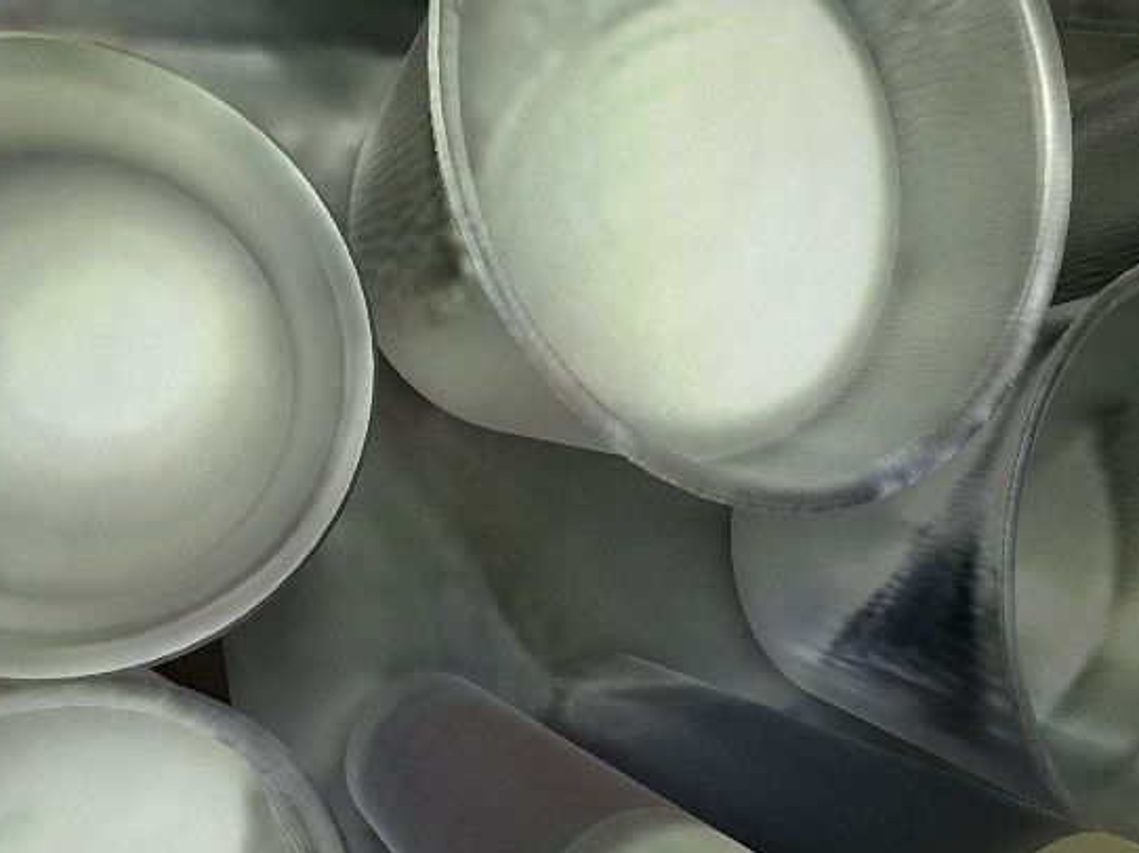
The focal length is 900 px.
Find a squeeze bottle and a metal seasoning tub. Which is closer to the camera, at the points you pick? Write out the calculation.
Squeeze bottle: at (457, 753), depth ≈ 23.7 cm
Metal seasoning tub: at (122, 335), depth ≈ 21.5 cm
Depths: 21.5 < 23.7
Answer: metal seasoning tub
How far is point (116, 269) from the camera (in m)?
0.214
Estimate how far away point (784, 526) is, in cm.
31.8
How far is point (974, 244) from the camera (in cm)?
23.9
